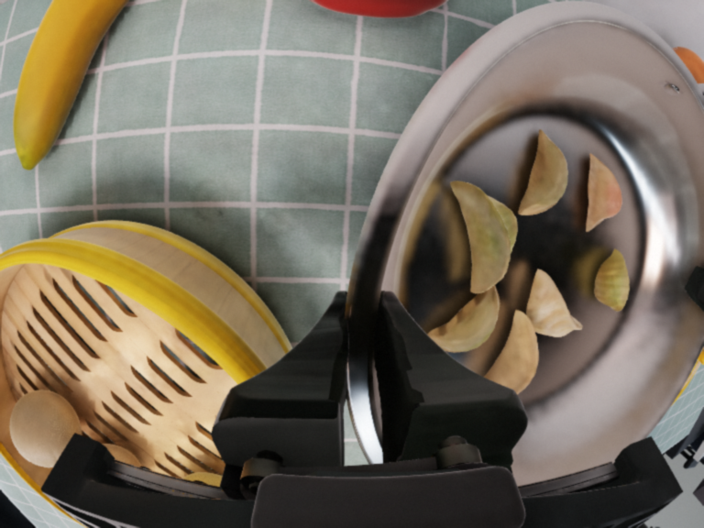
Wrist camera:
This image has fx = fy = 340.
which one closer to camera, the spot at (494, 100) or the white dumpling @ (549, 301)? the spot at (494, 100)
Ranking the yellow banana @ (63, 26) and the spot at (424, 25) by distance from the camera, which comes out farther? the spot at (424, 25)
Pick the nearer of the green dumpling @ (492, 219) and the spot at (338, 280). the green dumpling @ (492, 219)
Distance of the yellow banana @ (63, 26) relative to the spot at (296, 264)? approx. 179mm
In three-dimensional space, how far apart are the bun @ (40, 436) and the white dumpling @ (549, 301)? approx. 296mm
As seen in the photo, which lies farther from the camera: the bun @ (40, 436) or the spot at (527, 477)? the spot at (527, 477)
